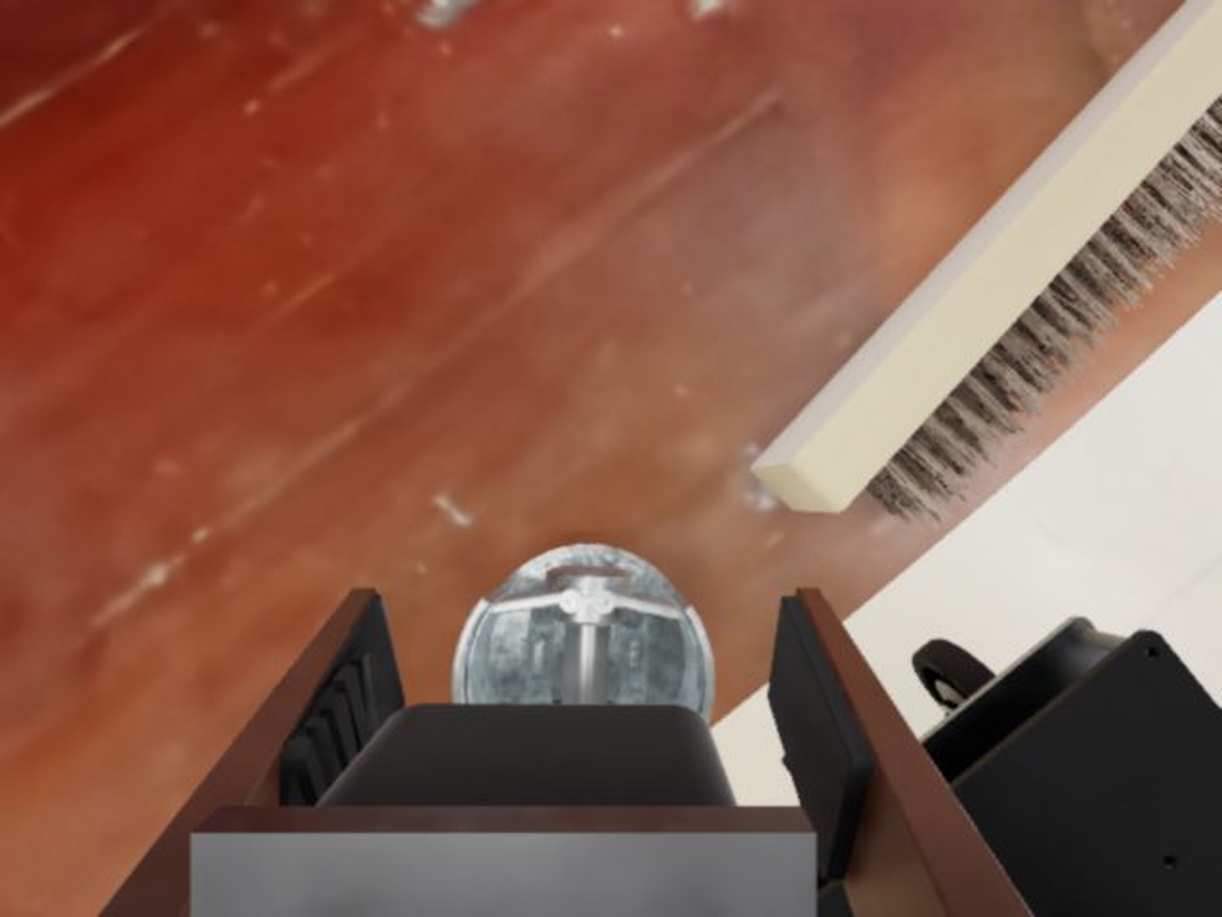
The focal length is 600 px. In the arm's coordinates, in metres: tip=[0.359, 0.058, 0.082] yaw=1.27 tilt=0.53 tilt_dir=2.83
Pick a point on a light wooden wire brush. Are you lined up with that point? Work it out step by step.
Light wooden wire brush: at (1180, 92)
Going straight down, the gripper lands at: (588, 639)
Offset right in the picture ≈ 0.132 m
Offset up in the picture ≈ 0.119 m
Picture right, in the arm's axes = (cos(yaw), sin(yaw)) = (cos(1.27), sin(1.27)) = (0.296, 0.955)
Picture up, in the arm's axes = (-sin(yaw), cos(yaw)) = (-0.955, 0.296)
Move = offset right × picture right + offset up × picture up = 0.132 × (0.296, 0.955) + 0.119 × (-0.955, 0.296) = (-0.075, 0.161) m
Target = tip + move = (0.359, 0.058) + (-0.075, 0.161) = (0.284, 0.219) m
Length of the move = √((-0.075)² + 0.161²) = 0.178 m
Lined up (within 0.02 m)? 0.178 ≥ 0.02, so no
